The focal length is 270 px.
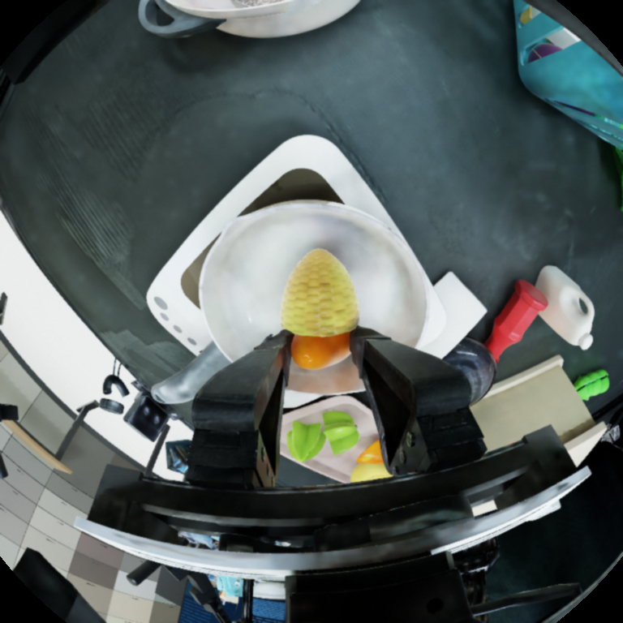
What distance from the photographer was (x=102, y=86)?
10.8 centimetres

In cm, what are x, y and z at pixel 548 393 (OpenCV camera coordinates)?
(24.7, 8.6, 19.9)

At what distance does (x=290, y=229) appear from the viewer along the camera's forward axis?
13.3 cm

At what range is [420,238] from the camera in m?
0.168

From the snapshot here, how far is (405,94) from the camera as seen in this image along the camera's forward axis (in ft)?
0.384

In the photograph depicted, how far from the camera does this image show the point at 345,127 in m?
0.133

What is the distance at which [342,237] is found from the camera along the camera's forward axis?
13.4cm

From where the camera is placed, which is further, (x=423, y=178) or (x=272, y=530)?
(x=423, y=178)

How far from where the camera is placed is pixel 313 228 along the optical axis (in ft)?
0.432

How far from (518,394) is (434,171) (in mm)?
240

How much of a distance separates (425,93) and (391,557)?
19.6cm

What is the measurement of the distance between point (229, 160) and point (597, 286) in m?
0.348

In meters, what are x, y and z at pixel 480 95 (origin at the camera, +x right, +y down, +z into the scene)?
(0.105, -0.134, 0.108)

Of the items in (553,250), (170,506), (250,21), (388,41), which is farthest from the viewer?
(553,250)

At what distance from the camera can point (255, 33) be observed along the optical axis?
0.292 feet

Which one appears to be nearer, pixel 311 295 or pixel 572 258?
pixel 311 295

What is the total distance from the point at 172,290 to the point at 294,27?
174mm

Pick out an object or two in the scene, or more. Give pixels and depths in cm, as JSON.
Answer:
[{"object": "green starfruit", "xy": [313, 440], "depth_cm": 27.4}]
